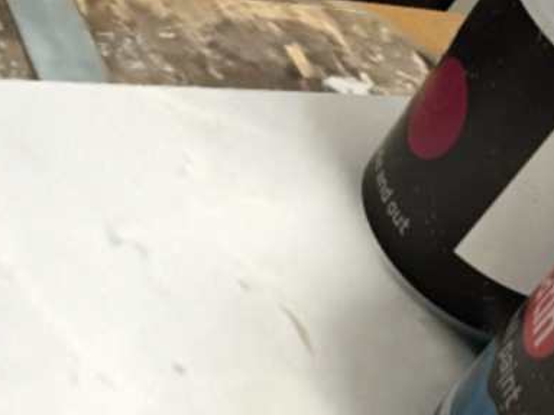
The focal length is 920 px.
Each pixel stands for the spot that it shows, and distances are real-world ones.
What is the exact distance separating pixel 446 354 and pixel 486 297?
0.025 m

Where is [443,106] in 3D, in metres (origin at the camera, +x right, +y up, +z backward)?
(0.056, 0.034, -0.308)

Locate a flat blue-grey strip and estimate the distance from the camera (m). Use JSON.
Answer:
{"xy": [41, 31], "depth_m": 0.394}

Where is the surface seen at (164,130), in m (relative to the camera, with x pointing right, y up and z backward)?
(-0.039, 0.027, -0.332)

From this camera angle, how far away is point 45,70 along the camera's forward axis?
37.9 centimetres

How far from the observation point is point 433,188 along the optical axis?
1.024 ft

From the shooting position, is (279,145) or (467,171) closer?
(467,171)

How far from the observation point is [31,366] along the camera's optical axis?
24.9cm

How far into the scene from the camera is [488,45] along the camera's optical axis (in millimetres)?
290

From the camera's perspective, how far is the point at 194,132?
338 millimetres

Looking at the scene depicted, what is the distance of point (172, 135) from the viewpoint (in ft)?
1.090

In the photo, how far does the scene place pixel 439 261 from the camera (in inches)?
12.52

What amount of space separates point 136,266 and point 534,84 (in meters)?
0.133

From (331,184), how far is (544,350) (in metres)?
0.139

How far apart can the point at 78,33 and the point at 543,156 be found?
0.214 metres

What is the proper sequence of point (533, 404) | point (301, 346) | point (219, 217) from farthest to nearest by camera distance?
1. point (219, 217)
2. point (301, 346)
3. point (533, 404)

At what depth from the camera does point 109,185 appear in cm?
30.3

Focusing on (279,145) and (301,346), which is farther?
(279,145)
